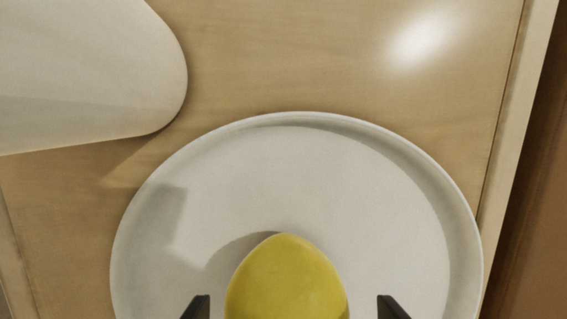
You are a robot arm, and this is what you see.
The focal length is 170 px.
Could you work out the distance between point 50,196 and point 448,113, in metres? 0.295 metres
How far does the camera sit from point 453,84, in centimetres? 11.7 centimetres
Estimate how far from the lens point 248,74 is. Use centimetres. 11.4 centimetres
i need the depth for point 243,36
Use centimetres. 11.0 centimetres
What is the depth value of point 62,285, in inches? 5.6 inches
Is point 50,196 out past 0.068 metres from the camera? yes
